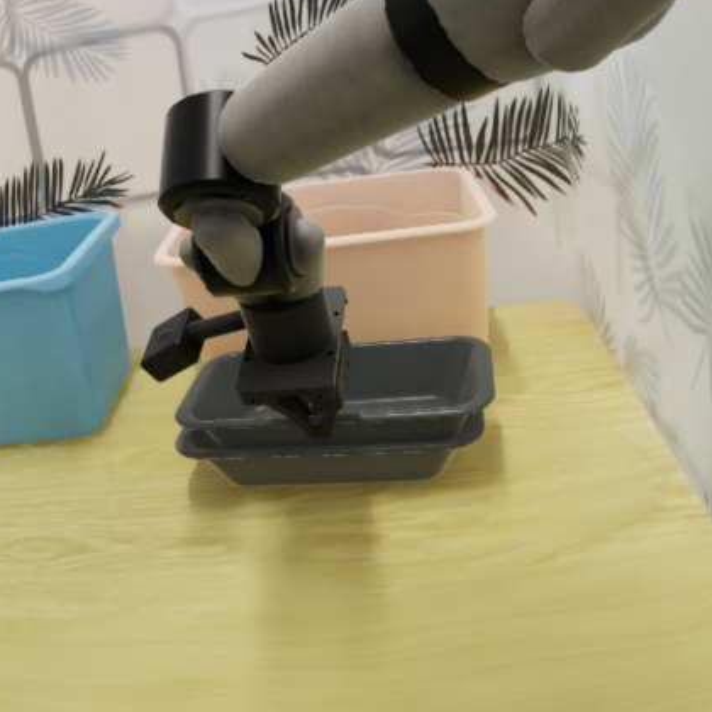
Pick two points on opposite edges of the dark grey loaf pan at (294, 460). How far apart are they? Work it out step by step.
True span: about 21.6 cm
Edges: (205, 460), (469, 444)
Span in the image = sqrt((469 - 205)^2 + (460 - 444)^2) = 264 px
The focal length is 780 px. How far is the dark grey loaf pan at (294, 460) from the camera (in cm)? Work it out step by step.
Distance from the camera = focal length * true span / span in the image = 780 * 21.6 / 264 = 63.8 cm
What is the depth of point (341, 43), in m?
0.291
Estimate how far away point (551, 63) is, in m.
0.243
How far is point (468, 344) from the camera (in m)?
0.665
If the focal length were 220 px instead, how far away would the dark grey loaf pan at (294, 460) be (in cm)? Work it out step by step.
Distance from the camera = focal length * true span / span in the image = 220 * 21.6 / 264 = 18.0 cm
